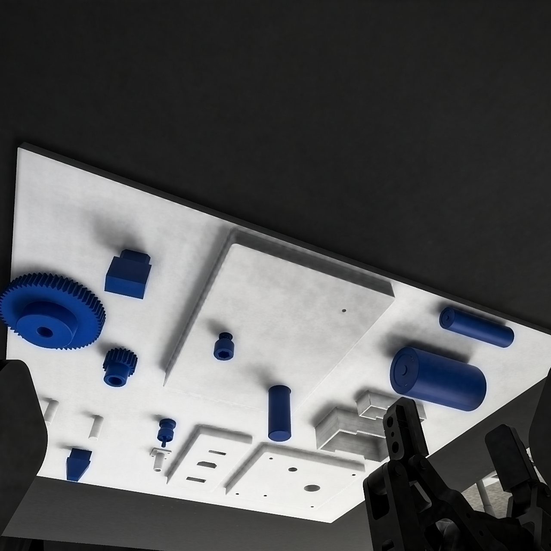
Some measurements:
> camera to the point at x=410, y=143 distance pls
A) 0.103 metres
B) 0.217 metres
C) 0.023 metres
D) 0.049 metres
B
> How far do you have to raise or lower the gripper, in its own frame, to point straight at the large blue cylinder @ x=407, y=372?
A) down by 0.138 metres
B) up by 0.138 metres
A
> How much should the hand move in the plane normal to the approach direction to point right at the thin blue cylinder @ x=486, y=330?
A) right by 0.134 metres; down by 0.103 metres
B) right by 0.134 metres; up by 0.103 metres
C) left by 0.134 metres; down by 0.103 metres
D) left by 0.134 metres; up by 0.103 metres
A
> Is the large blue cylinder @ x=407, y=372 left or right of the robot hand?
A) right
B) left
A
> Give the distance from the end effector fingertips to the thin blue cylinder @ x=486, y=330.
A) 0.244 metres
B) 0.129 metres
A
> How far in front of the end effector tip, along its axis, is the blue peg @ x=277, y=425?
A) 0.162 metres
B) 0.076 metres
A
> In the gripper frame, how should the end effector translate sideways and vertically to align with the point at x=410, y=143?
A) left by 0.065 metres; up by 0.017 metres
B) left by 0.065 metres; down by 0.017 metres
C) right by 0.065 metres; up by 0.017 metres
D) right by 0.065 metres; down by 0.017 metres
C
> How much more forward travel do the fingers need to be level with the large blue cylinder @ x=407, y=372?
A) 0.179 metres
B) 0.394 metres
A
